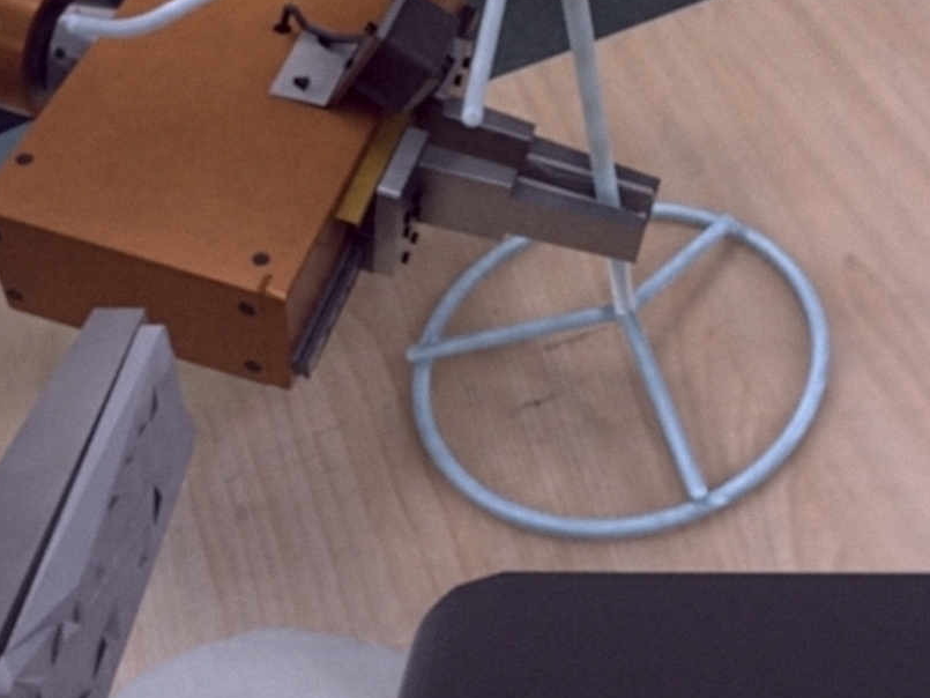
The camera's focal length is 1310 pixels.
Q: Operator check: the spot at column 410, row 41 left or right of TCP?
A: left
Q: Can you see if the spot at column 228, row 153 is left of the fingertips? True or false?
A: true
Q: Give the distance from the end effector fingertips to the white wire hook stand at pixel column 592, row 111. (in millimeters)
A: 241 mm
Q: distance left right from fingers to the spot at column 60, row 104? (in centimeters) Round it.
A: left: 15 cm
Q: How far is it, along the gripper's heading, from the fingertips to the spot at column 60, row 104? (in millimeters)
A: 223 mm
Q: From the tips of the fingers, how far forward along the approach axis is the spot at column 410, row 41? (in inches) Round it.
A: 9 in
